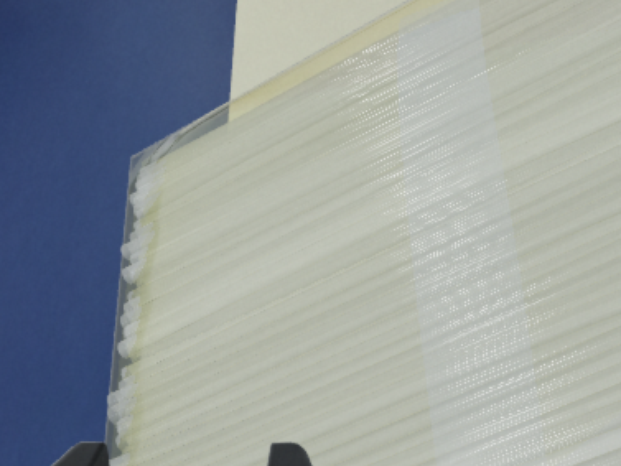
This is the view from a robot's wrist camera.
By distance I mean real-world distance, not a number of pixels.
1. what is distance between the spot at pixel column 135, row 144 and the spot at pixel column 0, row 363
around 220 mm
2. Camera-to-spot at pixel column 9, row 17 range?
around 1426 mm
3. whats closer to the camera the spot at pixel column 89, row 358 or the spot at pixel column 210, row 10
the spot at pixel column 89, row 358
